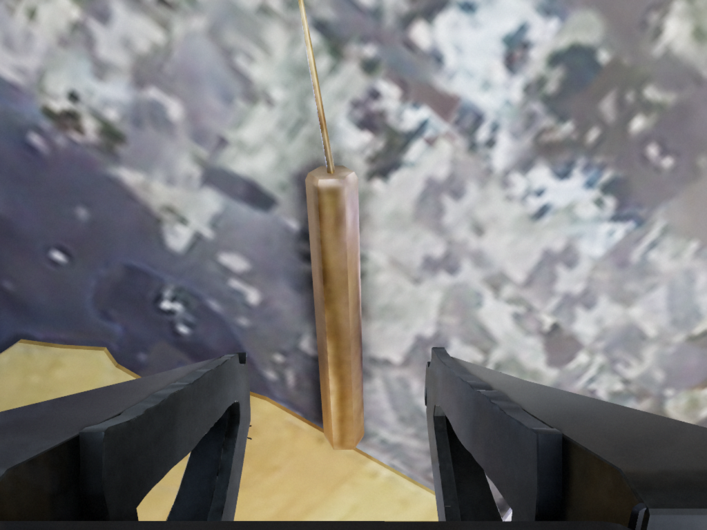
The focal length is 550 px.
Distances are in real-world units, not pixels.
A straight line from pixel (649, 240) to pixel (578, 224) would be 0.018 m long.
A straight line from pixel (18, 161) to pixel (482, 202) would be 0.103 m long.
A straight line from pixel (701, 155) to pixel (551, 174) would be 0.032 m long.
